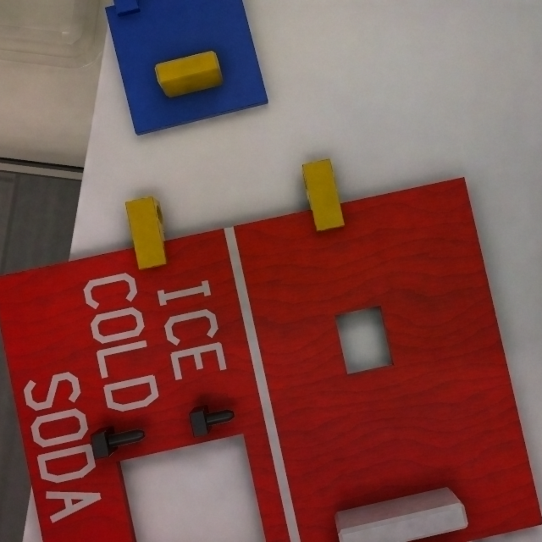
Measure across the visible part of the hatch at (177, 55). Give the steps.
True size ≈ 6.0 cm
Edge pixels: (120, 69), (251, 37)
Size in pixels = √((251 - 120)² + (69 - 37)²) = 135 px
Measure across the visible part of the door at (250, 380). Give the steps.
True size ≈ 20.5 cm
Edge pixels: (20, 430), (498, 328)
Size in pixels = √((498 - 20)² + (430 - 328)²) = 489 px
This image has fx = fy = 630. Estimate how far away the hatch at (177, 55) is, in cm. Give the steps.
Distance from the camera = focal length × true size / size in pixels = 630 × 6.0 / 135 = 28.0 cm
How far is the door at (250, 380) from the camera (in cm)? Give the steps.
Distance from the camera = focal length × true size / size in pixels = 630 × 20.5 / 489 = 26.4 cm
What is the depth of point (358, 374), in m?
0.266
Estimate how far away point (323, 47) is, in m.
0.284
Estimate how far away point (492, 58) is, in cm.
28.5
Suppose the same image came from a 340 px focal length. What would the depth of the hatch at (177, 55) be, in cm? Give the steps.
Distance from the camera = focal length × true size / size in pixels = 340 × 6.0 / 135 = 15.1 cm
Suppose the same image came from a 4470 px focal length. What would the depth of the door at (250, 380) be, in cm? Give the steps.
Distance from the camera = focal length × true size / size in pixels = 4470 × 20.5 / 489 = 187.4 cm
